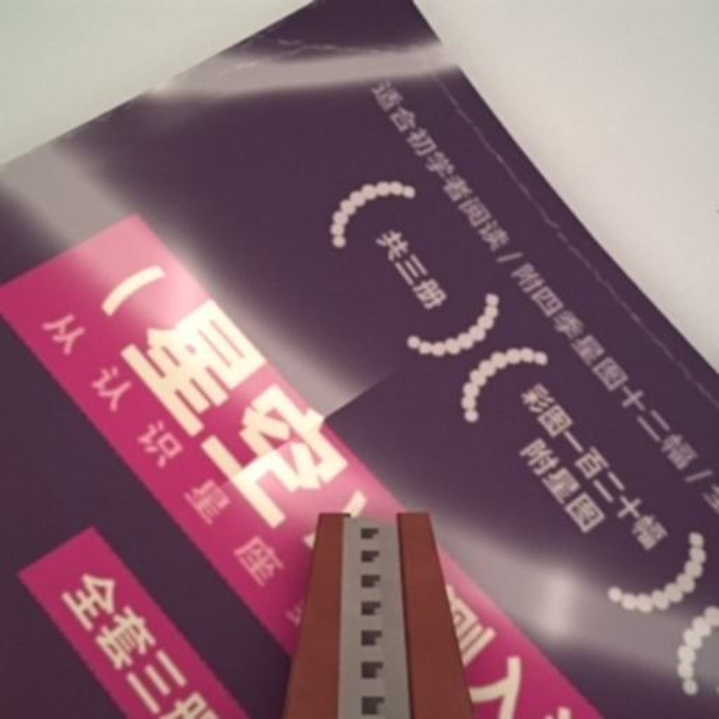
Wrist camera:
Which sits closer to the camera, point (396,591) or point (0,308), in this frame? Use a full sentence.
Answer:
Of point (396,591) and point (0,308), the one in front from the camera's view is point (396,591).
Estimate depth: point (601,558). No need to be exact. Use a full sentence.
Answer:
The estimated depth of point (601,558) from the camera is 0.11m.
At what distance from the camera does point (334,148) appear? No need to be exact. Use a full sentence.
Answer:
The distance between the lens and point (334,148) is 0.13m.
